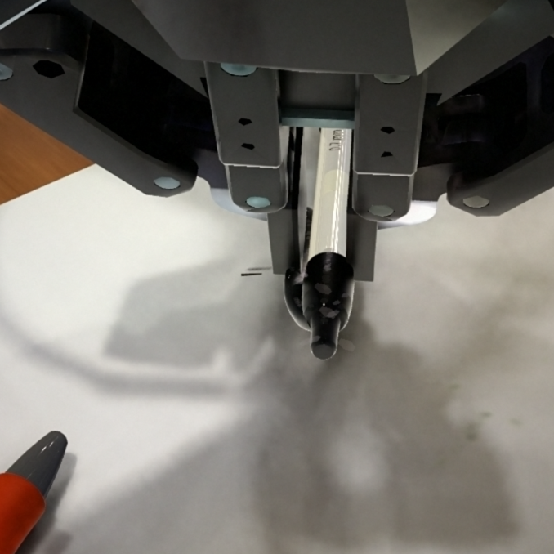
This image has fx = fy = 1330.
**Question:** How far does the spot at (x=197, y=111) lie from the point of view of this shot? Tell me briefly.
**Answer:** The camera depth at the spot at (x=197, y=111) is 0.271 metres.

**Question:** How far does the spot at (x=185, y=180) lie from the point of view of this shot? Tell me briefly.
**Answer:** The camera depth at the spot at (x=185, y=180) is 0.266 metres.

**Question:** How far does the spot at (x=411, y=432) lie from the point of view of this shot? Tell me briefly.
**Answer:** The camera depth at the spot at (x=411, y=432) is 0.283 metres.

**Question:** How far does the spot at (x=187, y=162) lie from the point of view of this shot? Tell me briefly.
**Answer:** The camera depth at the spot at (x=187, y=162) is 0.264 metres.

